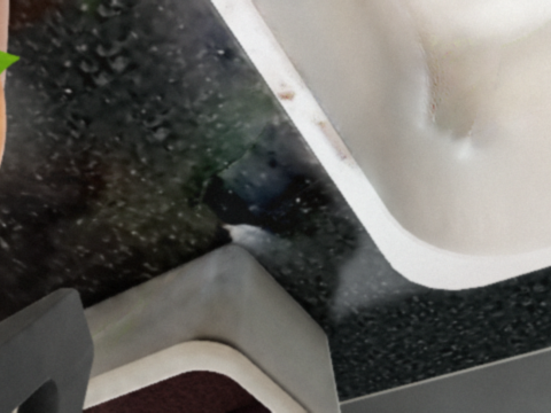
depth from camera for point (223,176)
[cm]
42.0 cm

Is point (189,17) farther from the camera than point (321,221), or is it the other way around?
point (321,221)

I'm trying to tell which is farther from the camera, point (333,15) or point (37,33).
point (333,15)

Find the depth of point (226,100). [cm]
38.5 cm

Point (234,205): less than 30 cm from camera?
no

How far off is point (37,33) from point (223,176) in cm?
12.3 cm

